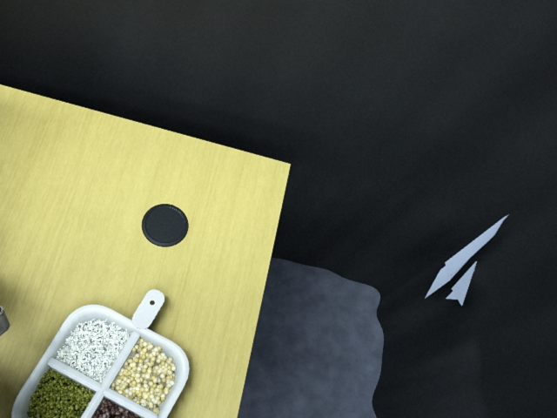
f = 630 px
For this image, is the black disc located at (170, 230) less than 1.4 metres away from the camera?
yes
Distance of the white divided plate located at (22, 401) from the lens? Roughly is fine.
~0.70 metres
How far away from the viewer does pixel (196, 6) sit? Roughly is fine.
~0.81 metres
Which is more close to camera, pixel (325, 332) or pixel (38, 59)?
pixel (38, 59)
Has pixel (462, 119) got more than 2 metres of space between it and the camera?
no
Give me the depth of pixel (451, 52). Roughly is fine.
~0.83 metres
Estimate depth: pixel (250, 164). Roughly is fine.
~0.90 metres
